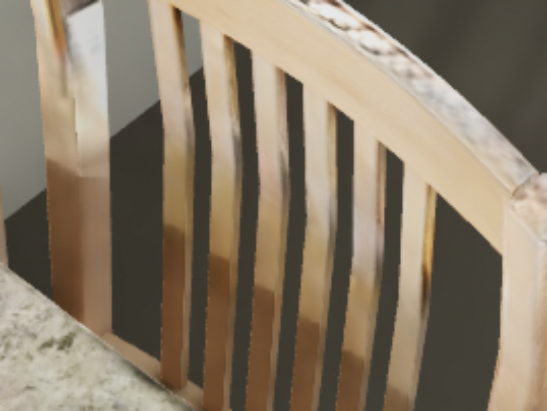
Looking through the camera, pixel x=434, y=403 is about 6.5 feet away.
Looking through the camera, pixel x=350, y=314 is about 3.4 feet away.
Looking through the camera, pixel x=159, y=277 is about 7.1 feet away.
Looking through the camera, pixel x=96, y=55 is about 3.7 feet away.
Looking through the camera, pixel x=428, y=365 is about 6.6 feet away.
